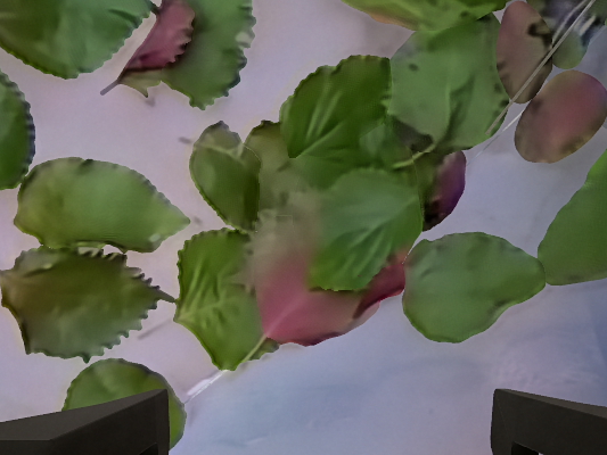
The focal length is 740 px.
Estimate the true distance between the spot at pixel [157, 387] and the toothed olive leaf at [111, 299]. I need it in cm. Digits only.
5.1
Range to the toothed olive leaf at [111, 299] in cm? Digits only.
37.6
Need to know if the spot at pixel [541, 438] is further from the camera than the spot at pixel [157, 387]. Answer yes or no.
No.
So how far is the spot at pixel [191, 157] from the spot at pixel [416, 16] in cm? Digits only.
14.3
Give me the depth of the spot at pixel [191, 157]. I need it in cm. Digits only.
38.4
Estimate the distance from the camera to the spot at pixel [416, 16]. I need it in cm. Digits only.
40.3
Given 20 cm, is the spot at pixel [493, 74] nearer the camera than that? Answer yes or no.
No.
